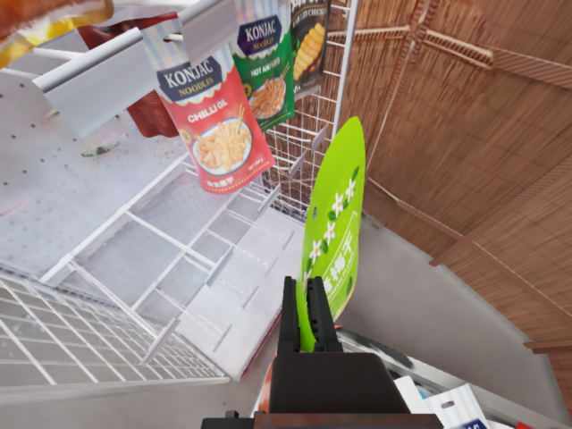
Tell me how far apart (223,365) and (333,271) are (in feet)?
3.109

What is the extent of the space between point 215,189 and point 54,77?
267 millimetres

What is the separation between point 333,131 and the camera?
2.305 feet

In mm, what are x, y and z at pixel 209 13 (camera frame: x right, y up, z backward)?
(-72, 189, -228)

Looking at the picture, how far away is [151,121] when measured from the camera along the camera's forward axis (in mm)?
415

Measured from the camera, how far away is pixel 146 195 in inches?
22.87

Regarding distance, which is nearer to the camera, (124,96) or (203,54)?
(124,96)

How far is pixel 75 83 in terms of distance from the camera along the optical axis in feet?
0.540

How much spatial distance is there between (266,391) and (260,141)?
379 mm

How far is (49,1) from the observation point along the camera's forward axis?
0.663ft

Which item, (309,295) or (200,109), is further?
(200,109)

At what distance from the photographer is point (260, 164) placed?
1.409 ft

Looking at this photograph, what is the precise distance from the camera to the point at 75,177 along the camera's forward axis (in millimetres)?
466

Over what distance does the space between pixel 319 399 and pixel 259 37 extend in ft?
1.532

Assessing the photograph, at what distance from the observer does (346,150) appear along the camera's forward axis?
159mm

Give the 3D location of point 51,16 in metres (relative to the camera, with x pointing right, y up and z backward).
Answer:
(-0.201, 0.170, -0.207)

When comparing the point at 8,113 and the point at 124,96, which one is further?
the point at 8,113
